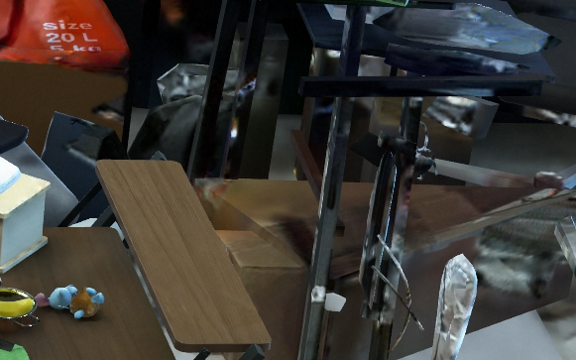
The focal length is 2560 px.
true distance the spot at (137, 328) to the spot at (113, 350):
0.09 meters
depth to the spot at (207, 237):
4.12 meters
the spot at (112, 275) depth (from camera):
4.24 meters
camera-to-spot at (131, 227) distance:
4.12 meters
